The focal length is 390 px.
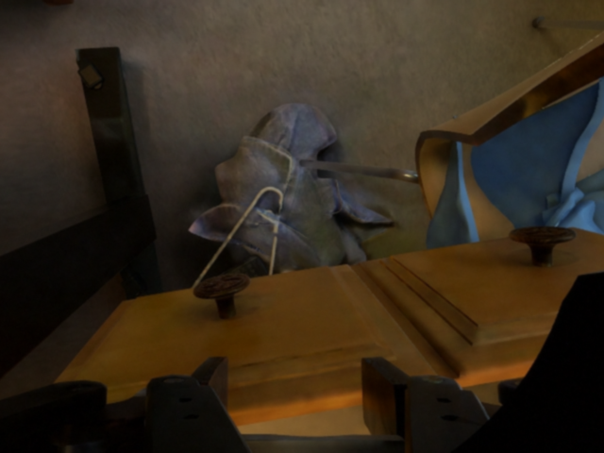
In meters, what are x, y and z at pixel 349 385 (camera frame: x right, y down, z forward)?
(0.019, 0.063, 0.156)

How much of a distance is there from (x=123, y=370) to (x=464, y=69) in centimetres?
91.9

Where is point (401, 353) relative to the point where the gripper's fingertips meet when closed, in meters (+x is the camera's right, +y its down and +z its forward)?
(0.046, 0.000, 0.037)

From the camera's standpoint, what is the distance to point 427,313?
0.203m

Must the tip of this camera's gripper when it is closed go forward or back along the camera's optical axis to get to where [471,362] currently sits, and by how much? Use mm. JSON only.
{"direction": "forward", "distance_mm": 26}

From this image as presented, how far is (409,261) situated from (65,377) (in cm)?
21.1

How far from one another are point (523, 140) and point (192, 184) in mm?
646

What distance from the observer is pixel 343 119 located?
865mm

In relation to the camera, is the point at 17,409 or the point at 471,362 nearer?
the point at 17,409

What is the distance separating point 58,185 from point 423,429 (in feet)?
3.175

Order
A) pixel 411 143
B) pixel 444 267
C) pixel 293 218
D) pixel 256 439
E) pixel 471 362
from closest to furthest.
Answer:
1. pixel 256 439
2. pixel 471 362
3. pixel 444 267
4. pixel 293 218
5. pixel 411 143

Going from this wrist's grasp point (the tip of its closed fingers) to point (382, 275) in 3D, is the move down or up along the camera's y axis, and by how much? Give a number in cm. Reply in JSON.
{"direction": "up", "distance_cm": 2.3}

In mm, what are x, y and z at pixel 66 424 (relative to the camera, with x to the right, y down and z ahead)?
(-47, 40, 75)

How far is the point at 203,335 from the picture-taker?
19.6 cm

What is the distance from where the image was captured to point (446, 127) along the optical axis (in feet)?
1.116

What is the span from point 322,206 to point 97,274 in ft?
1.460

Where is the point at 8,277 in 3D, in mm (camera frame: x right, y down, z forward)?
(-271, 47, 340)

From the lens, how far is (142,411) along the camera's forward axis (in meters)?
0.083

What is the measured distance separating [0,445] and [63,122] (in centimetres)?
91.8

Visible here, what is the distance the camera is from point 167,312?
23.1cm

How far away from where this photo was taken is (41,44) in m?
0.772

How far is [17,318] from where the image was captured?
0.345 metres

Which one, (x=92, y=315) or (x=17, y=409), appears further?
(x=92, y=315)

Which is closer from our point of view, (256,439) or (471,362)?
(256,439)

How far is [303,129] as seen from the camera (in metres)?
0.800

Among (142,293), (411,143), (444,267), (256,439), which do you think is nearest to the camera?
(256,439)

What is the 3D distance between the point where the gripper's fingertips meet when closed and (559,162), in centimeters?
41.2
